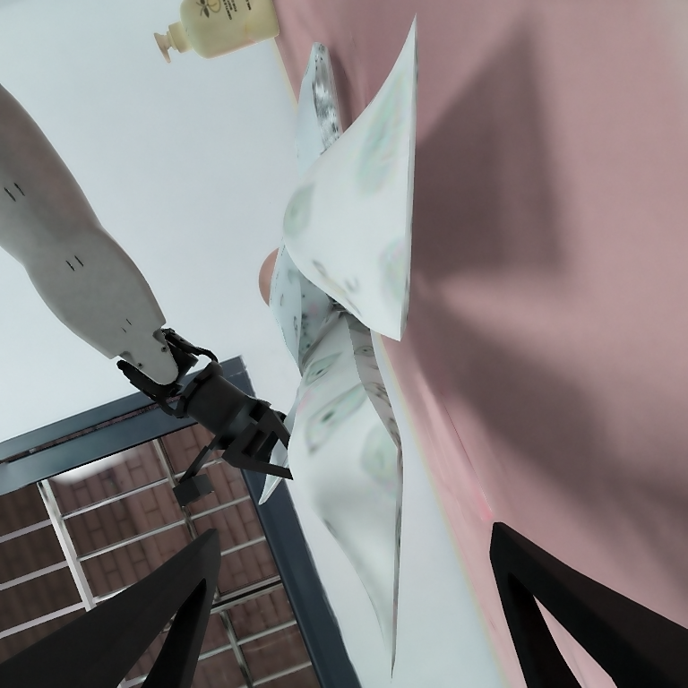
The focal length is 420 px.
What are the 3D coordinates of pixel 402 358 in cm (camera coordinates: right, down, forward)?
(8.1, 2.0, 58.4)

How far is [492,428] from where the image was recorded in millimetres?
284

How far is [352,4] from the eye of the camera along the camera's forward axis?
25.3 centimetres

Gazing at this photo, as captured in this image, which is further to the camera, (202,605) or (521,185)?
(521,185)

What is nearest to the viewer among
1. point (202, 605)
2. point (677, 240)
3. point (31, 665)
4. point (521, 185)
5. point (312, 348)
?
point (31, 665)

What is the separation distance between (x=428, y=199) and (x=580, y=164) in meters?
0.14

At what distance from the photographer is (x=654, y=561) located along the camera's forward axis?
149 mm

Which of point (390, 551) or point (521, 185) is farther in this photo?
point (521, 185)

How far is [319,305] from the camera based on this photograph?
32.5cm

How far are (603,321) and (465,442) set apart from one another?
0.27 meters

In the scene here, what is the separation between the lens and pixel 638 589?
6.58 inches

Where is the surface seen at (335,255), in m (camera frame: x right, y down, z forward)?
(-0.003, -0.027, 0.130)

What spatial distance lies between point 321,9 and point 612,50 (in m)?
0.32

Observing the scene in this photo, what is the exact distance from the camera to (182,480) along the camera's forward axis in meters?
0.46

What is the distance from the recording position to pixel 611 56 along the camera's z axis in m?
0.09

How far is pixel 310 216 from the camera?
5.21 inches

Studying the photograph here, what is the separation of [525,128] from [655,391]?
0.09 m
